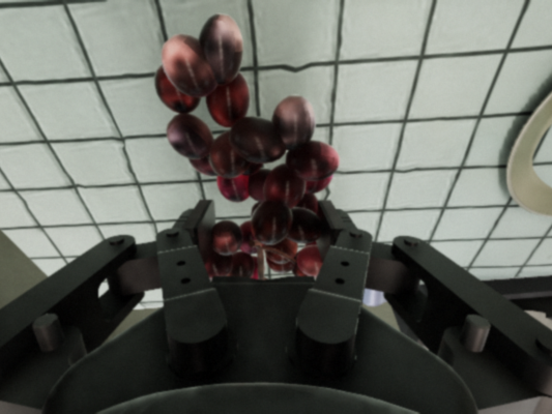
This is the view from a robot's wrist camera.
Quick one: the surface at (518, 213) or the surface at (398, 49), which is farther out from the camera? surface at (518, 213)
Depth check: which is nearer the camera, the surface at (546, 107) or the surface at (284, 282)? surface at (284, 282)
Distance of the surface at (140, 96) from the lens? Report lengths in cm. 18.1
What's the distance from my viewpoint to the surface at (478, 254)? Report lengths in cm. 27.5
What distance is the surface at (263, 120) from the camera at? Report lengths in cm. 10.9
